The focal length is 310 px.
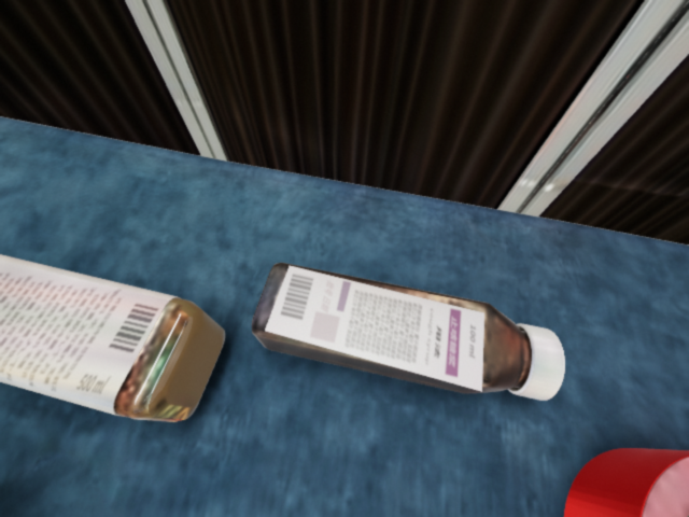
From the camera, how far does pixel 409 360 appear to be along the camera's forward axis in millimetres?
151

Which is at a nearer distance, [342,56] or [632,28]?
[632,28]

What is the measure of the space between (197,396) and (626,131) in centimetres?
40.1

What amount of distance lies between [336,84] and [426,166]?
146 millimetres

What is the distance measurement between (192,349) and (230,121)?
450 mm

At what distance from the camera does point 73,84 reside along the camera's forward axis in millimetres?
428

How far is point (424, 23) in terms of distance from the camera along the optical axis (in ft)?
0.90

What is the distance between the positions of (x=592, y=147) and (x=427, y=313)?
0.26 meters

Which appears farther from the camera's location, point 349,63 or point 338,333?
point 349,63

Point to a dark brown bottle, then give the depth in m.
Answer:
[399, 329], 0.159 m

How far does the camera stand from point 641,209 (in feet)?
1.22

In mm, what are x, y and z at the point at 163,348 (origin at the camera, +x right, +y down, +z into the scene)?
(-82, 41, 142)

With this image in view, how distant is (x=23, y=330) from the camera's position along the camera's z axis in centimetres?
14.4

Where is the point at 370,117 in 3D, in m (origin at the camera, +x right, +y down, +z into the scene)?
(0.032, -0.169, 0.376)

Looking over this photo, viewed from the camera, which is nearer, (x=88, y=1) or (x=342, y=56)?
(x=342, y=56)

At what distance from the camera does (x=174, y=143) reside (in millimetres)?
545

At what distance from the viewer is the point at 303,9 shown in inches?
12.30

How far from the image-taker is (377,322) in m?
0.16
